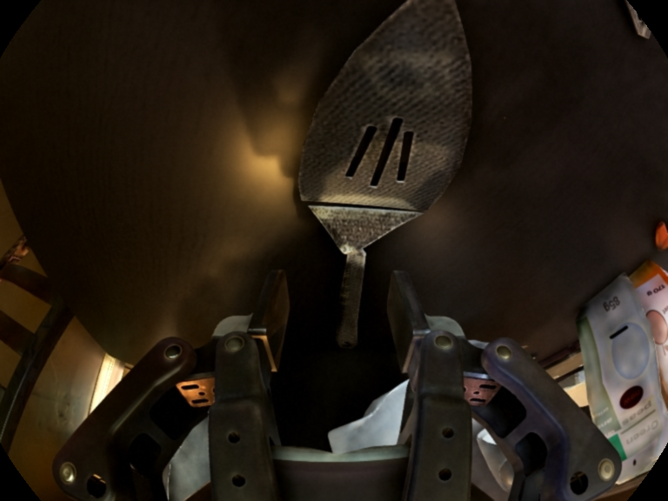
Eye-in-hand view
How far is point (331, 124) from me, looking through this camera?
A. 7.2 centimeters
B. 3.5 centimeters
A.
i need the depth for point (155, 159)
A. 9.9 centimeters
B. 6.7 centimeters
A.
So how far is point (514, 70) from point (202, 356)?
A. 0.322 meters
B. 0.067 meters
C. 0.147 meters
C.
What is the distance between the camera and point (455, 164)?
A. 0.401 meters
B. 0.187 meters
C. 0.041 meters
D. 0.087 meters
D.
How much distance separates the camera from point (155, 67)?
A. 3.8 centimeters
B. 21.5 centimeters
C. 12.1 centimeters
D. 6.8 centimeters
D.
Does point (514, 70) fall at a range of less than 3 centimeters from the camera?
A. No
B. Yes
A.
